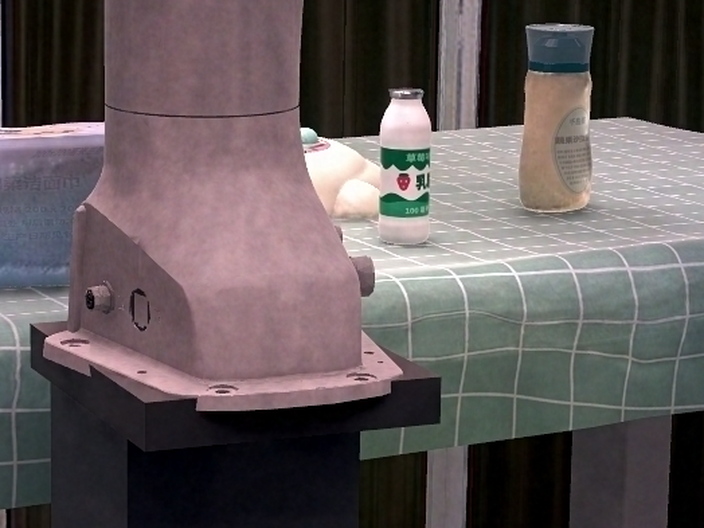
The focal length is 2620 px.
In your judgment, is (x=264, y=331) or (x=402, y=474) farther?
(x=402, y=474)

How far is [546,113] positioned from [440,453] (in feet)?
2.705

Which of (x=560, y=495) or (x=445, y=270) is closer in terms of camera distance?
(x=445, y=270)

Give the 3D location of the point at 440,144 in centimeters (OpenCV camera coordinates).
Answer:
(8.1, -11.1, 243.1)

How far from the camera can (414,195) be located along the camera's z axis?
1924mm

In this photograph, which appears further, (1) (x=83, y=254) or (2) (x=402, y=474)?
(2) (x=402, y=474)

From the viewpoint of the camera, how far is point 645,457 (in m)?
2.279

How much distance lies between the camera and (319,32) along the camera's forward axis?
2.715m

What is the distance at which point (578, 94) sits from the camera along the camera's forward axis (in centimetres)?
206.9

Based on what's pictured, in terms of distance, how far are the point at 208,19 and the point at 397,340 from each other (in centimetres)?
41.4

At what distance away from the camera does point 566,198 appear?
207.7 cm

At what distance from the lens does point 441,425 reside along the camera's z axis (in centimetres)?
180.8

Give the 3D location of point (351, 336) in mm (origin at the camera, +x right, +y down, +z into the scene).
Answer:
(0, 39, 1415)

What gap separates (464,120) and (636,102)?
0.181 meters

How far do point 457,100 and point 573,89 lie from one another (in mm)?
691

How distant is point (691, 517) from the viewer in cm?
277.6

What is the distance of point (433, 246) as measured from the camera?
6.357ft
